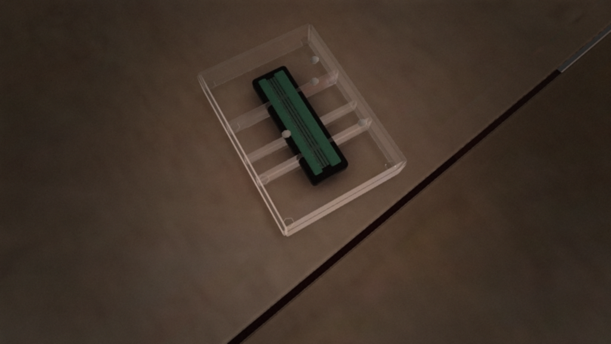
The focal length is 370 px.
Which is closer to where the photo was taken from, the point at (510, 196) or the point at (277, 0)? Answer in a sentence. The point at (510, 196) is the nearer one.
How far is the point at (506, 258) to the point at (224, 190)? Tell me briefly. 8.7 centimetres or so.
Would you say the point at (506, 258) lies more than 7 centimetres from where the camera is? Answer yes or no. Yes.
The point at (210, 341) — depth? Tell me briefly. 9.9 centimetres from the camera.
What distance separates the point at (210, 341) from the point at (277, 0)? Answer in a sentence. I'd say 11.7 centimetres.
